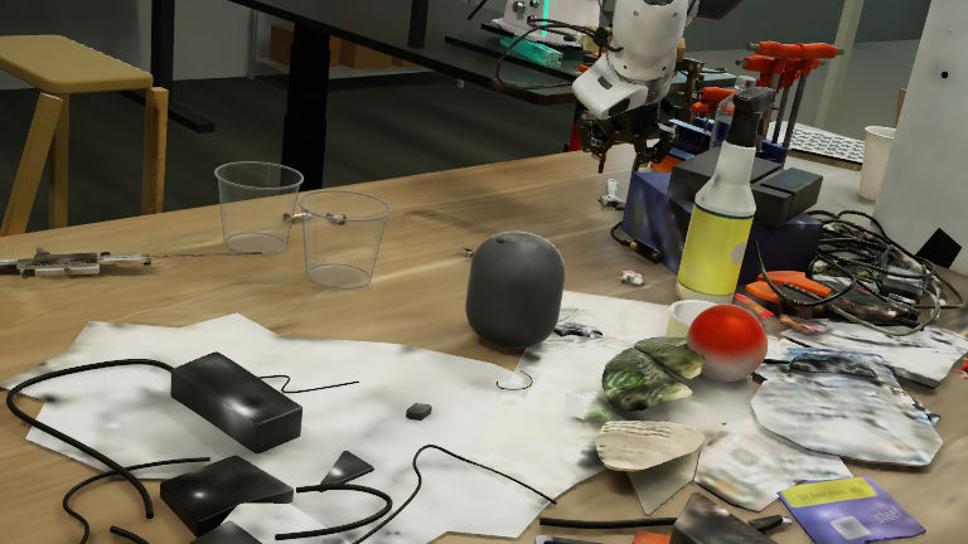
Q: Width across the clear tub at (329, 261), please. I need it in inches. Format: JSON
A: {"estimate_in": 3.2}
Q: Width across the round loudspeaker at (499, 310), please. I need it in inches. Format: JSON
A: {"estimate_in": 3.6}
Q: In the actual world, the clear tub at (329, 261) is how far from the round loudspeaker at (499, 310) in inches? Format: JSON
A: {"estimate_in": 8.3}
